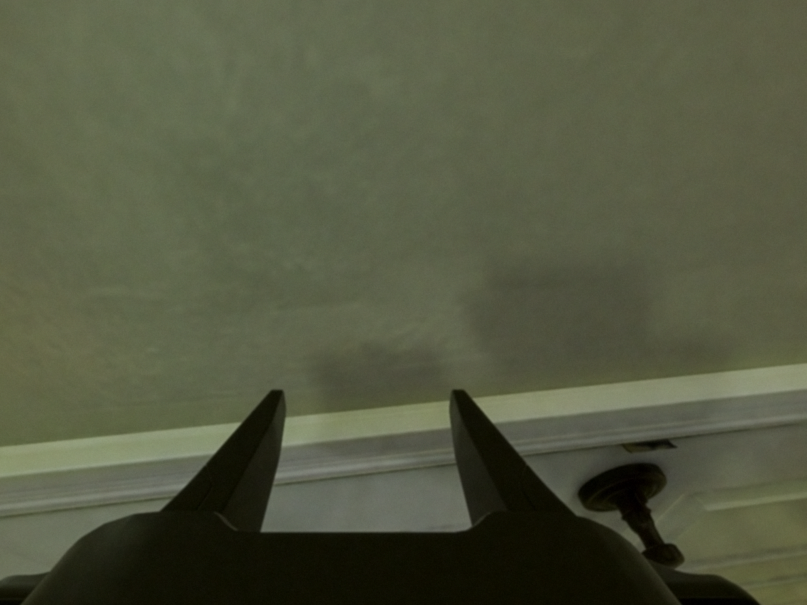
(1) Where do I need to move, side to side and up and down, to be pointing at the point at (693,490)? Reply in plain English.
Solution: Aligning the claw with the point at (693,490) in the gripper's frame takes 27.2 centimeters right and 22.6 centimeters down.
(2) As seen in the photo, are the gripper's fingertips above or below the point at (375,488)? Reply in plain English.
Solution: The gripper's fingertips appear above the point at (375,488) in the photo.
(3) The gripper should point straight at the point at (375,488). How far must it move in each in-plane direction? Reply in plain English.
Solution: To aim the arm at the point at (375,488), jog it 0.4 centimeters right and 16.1 centimeters down.
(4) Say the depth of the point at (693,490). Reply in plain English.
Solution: Along the camera's viewing axis, the point at (693,490) is 35.0 centimeters out.
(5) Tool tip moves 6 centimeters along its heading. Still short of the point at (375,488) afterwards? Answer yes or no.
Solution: yes
